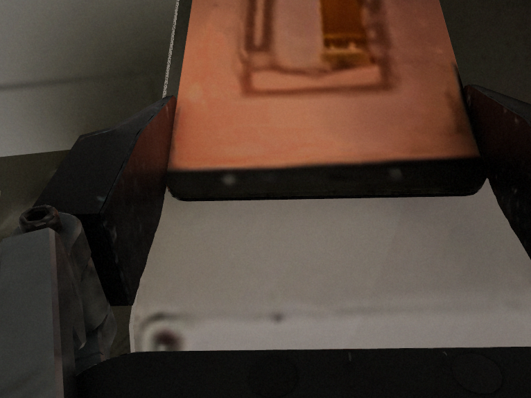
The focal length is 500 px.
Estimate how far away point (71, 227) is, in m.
0.07
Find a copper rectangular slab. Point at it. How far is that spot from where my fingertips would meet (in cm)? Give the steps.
Where the fingertips would meet: pixel (317, 95), depth ≈ 13.0 cm
Copper rectangular slab: pixel (323, 71), depth ≈ 13.1 cm
Forward = object depth − fingertip depth = 13.1 − 13.0 = 0.1 cm
Right of the fingertips ≈ 0.2 cm
Down from the fingertips ≈ -0.6 cm
Straight-line distance = √(forward² + right² + down²) = √(0.1² + 0.2² + (-0.6)²) = 0.6 cm
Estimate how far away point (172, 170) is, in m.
0.12
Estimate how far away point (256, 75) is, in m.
0.13
